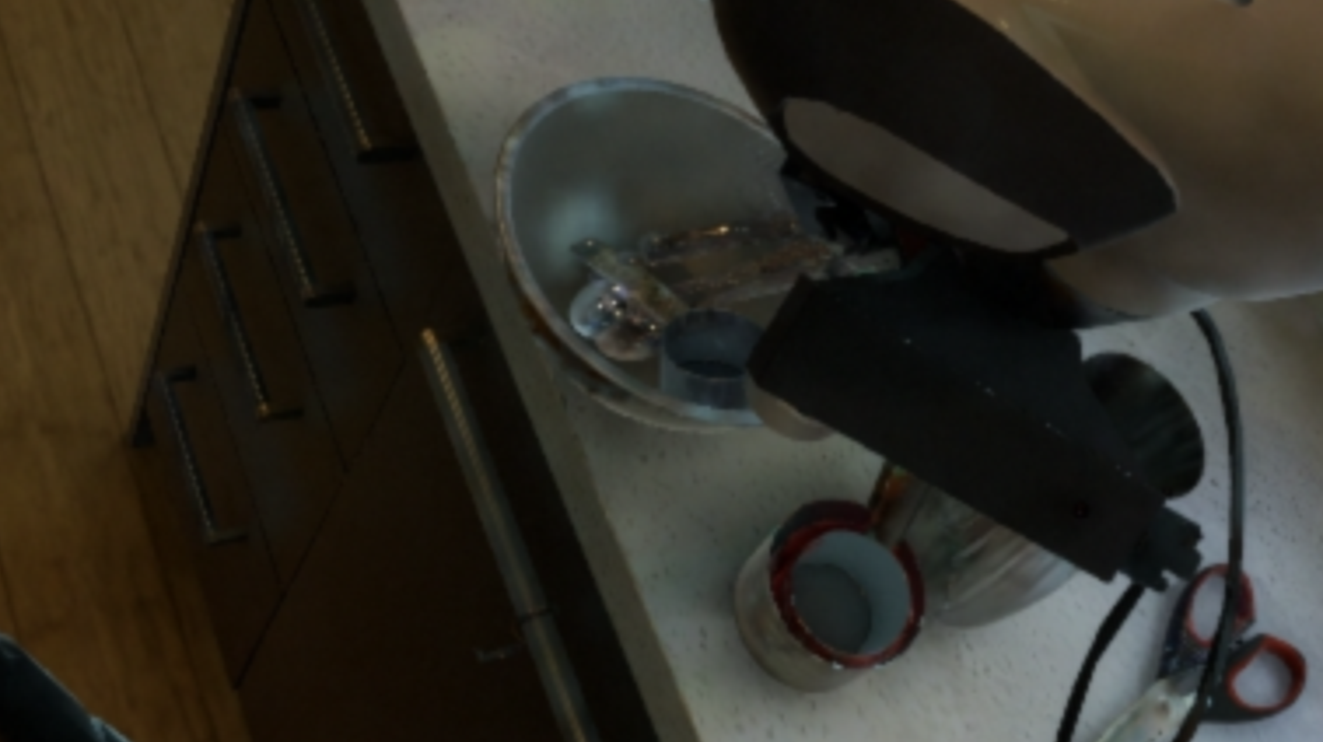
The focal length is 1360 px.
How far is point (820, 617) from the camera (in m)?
0.645
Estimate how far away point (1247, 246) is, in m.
0.299
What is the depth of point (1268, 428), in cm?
93.2
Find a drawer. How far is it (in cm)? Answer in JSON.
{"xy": [288, 148], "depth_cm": 94.1}
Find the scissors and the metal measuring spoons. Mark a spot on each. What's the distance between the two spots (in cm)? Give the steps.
Scissors: at (1153, 715), depth ≈ 73.2 cm
Metal measuring spoons: at (638, 334), depth ≈ 66.1 cm
Difference in the image plane ≈ 33.4 cm
Depth difference = 73.2 - 66.1 = 7.1 cm
Distance = √(difference in the image plane² + depth difference²) = √(33.4² + 7.1²) = 34.1 cm
